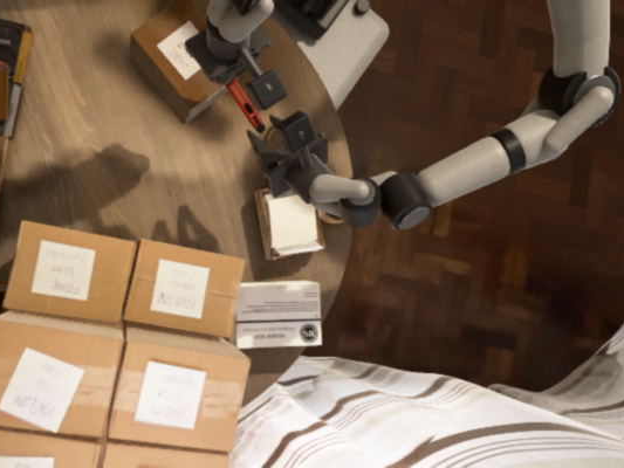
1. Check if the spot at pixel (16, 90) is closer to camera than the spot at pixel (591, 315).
Yes
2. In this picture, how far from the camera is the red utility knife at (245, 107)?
38.8 inches
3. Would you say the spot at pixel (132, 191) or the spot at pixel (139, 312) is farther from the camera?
The spot at pixel (132, 191)
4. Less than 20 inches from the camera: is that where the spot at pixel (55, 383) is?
No
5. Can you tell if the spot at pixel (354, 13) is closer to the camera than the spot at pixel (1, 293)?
No
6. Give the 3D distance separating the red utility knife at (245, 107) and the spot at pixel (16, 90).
15.7 inches
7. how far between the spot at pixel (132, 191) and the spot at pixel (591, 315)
68.8 inches
